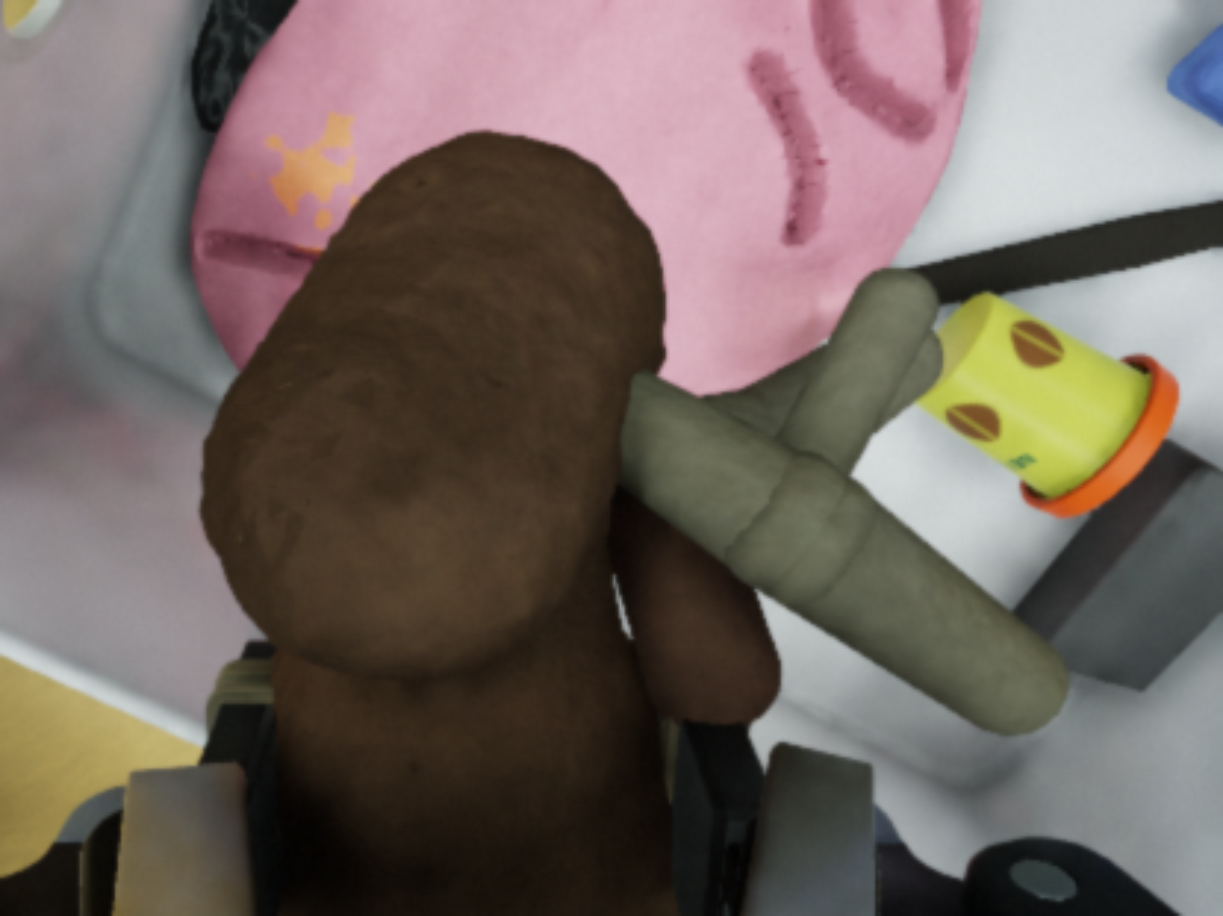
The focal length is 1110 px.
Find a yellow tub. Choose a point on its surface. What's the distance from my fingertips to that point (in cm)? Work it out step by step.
Where the fingertips would meet: pixel (476, 700), depth ~ 14.8 cm
Yellow tub: pixel (1062, 413), depth ~ 30.2 cm
Forward = object depth - fingertip depth = 30.2 - 14.8 = 15.4 cm
Right of the fingertips ~ 16.1 cm
Down from the fingertips ~ -6.0 cm
Distance = sqrt(forward**2 + right**2 + down**2) = sqrt(15.4**2 + 16.1**2 + (-6.0)**2) = 23.1 cm
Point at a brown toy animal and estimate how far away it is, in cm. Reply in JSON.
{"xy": [478, 349], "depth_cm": 9.3}
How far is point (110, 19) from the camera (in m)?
0.244
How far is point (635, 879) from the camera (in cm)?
12.6
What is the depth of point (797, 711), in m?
0.387
